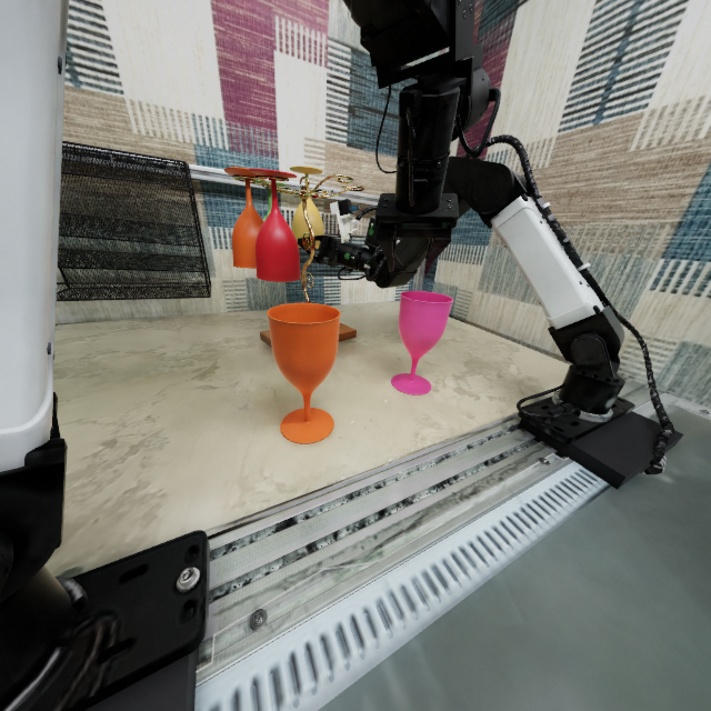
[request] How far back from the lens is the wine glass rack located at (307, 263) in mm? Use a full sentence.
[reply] The distance from the camera to the wine glass rack located at (307, 263) comes out to 579 millimeters.
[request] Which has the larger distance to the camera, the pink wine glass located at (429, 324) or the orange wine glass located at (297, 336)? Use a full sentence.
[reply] Of the pink wine glass located at (429, 324) and the orange wine glass located at (297, 336), the more distant from the viewpoint is the pink wine glass.
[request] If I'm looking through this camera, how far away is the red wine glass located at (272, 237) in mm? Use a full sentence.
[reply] As far as I can tell, the red wine glass located at (272, 237) is 436 millimeters from the camera.
